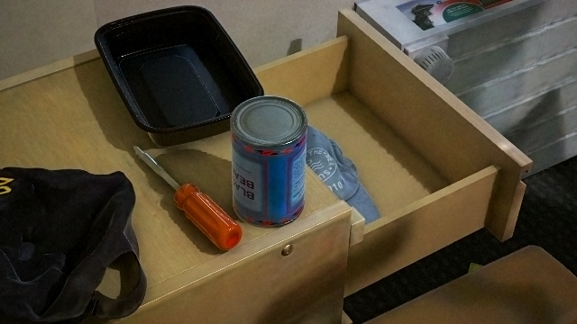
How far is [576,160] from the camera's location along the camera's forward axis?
2108mm

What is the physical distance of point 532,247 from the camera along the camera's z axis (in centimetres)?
97.5

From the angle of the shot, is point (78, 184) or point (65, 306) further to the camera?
point (78, 184)

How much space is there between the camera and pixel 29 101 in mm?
1079

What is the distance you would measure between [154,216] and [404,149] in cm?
47.0

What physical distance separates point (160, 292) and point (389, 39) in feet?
2.220

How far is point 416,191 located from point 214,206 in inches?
15.97

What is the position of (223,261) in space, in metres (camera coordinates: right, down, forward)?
(-0.064, 0.097, 0.901)

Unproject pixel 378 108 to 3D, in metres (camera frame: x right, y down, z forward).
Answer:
(0.131, -0.078, 1.346)

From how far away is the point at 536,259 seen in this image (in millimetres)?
960

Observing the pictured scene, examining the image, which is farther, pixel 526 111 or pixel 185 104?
pixel 526 111

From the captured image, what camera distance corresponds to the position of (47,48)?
4.024ft

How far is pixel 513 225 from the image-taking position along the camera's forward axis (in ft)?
3.907

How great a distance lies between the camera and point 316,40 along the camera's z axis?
147.5cm

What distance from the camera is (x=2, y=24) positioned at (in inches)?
46.10

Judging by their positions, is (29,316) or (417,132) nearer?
(29,316)

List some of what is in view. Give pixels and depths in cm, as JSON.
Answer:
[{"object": "blue can", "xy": [281, 124], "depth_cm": 88.7}, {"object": "black tray", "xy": [169, 101], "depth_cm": 107.7}, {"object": "orange cylinder", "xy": [200, 213], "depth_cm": 91.5}, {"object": "open wooden drawer", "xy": [354, 229], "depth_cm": 98.5}]

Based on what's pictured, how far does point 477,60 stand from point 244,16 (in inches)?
15.69
